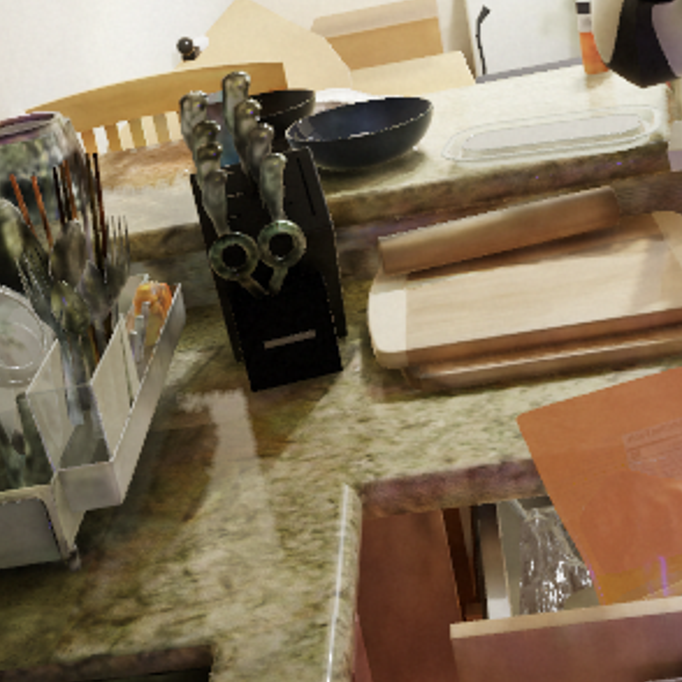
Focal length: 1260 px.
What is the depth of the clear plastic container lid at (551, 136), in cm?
144.4
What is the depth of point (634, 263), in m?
1.307
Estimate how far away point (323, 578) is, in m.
0.951
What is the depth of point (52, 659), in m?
0.926
